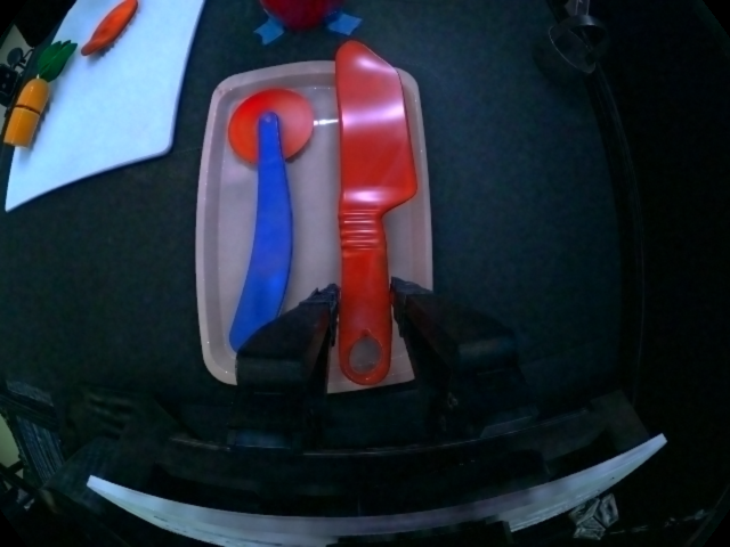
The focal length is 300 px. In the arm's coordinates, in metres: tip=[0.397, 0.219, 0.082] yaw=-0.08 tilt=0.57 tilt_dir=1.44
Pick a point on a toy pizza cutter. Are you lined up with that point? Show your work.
Toy pizza cutter: pixel (281, 130)
Where the gripper would land: (360, 283)
Offset right in the image ≈ -0.049 m
Offset up in the image ≈ 0.101 m
Image right, in the arm's axes = (cos(yaw), sin(yaw)) = (cos(-0.08), sin(-0.08)) = (0.997, -0.080)
Image up, in the arm's axes = (-sin(yaw), cos(yaw)) = (0.080, 0.997)
Move = offset right · image right + offset up · image up = -0.049 · (0.997, -0.080) + 0.101 · (0.080, 0.997) = (-0.041, 0.105) m
Target = tip + move = (0.397, 0.219) + (-0.041, 0.105) = (0.356, 0.324) m
Length of the move = √((-0.041)² + 0.105²) = 0.113 m
Lined up (within 0.02 m)? 0.113 ≥ 0.02, so no
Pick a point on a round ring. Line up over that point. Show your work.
Round ring: pixel (567, 51)
Where the gripper would land: (360, 283)
Offset right in the image ≈ 0.216 m
Offset up in the image ≈ 0.224 m
Image right, in the arm's axes = (cos(yaw), sin(yaw)) = (cos(-0.08), sin(-0.08)) = (0.997, -0.080)
Image up, in the arm's axes = (-sin(yaw), cos(yaw)) = (0.080, 0.997)
Move = offset right · image right + offset up · image up = 0.216 · (0.997, -0.080) + 0.224 · (0.080, 0.997) = (0.233, 0.206) m
Target = tip + move = (0.397, 0.219) + (0.233, 0.206) = (0.630, 0.425) m
Length of the move = √(0.233² + 0.206²) = 0.311 m
Lined up before moving (within 0.02 m)? 0.311 ≥ 0.02, so no
